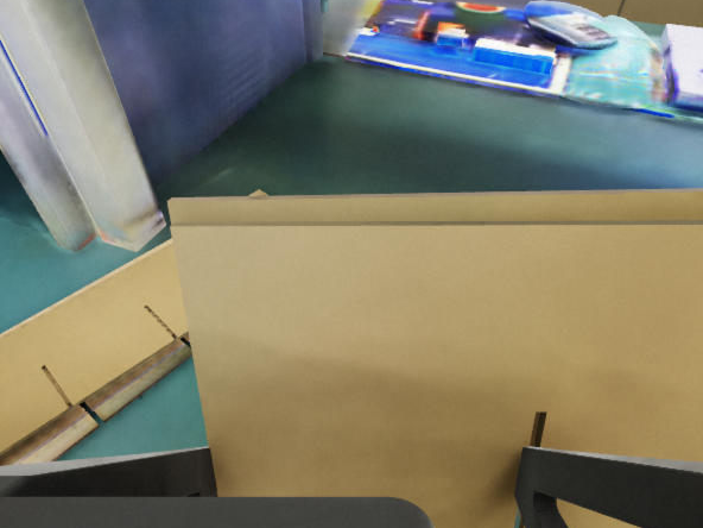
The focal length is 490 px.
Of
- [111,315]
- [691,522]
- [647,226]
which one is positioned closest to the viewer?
[691,522]

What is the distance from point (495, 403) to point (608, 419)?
0.097 feet

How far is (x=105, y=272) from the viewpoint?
47.6 cm

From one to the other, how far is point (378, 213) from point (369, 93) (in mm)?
683

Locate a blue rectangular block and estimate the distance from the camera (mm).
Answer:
[523,62], 772 mm

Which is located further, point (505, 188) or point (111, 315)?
point (505, 188)

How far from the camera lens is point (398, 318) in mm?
112

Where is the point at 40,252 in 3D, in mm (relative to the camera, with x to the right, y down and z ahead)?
(-308, -11, 498)

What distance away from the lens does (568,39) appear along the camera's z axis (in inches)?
31.68

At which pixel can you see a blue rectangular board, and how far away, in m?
(466,69), 0.780 m

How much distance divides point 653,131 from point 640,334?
672 mm

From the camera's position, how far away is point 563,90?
0.724 meters

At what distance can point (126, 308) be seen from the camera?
41.7 cm

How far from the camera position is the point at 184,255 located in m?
0.106

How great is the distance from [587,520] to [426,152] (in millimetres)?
534

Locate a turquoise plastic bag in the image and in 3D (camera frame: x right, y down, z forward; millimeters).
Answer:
[628, 60], at (440, -322, 791)

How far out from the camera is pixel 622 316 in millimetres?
111

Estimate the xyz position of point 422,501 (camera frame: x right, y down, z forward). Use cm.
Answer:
(2.0, 6.6, 13.4)

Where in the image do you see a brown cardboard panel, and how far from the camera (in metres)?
(360, 207), 0.105 metres

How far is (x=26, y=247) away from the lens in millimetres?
503

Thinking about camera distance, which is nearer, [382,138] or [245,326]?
[245,326]
